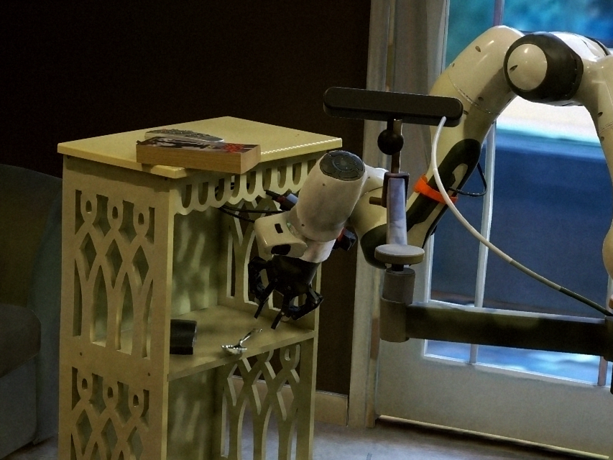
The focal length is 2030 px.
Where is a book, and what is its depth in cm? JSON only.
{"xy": [242, 157], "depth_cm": 311.4}
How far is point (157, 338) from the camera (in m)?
3.213
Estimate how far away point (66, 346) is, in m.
3.345
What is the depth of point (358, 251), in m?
5.329
